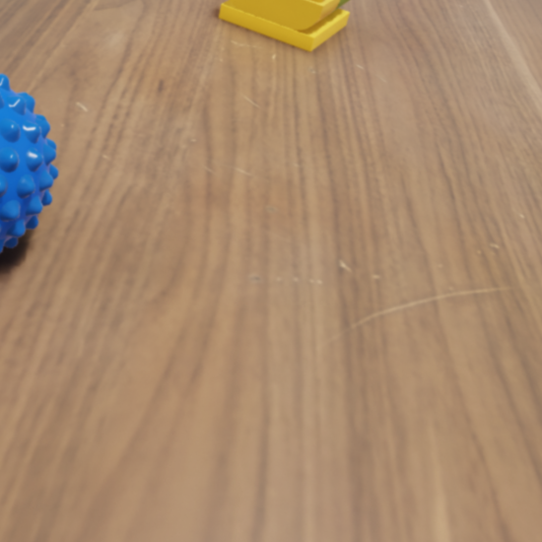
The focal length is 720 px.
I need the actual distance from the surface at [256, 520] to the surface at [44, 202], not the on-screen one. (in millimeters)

115 millimetres.

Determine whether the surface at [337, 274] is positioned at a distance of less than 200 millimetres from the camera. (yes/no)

No.

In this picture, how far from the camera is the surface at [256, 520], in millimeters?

188 millimetres.

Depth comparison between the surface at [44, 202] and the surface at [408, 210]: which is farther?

The surface at [408, 210].

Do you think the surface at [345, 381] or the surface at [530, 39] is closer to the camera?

The surface at [345, 381].

